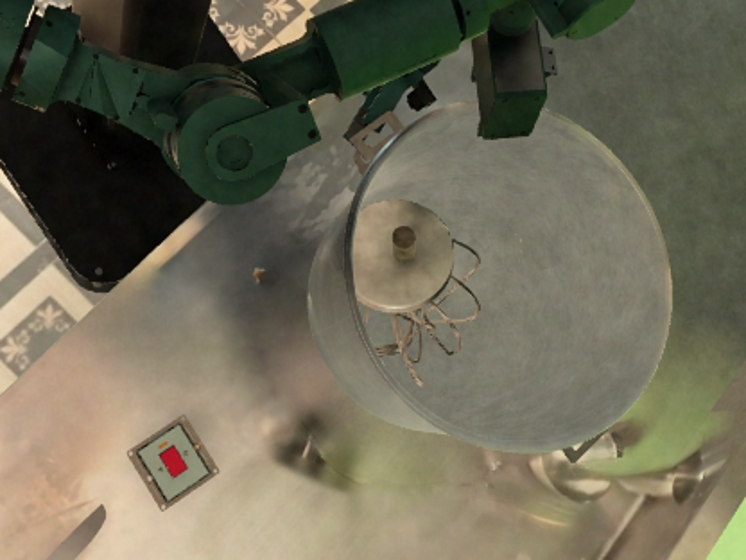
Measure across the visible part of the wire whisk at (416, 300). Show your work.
True span ≈ 21.3 cm
Opposite edges: (416, 202), (416, 384)
Span in the image = 384 − 202 = 182 px
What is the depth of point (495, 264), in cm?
118.4
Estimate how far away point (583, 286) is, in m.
1.044
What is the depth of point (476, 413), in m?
1.097
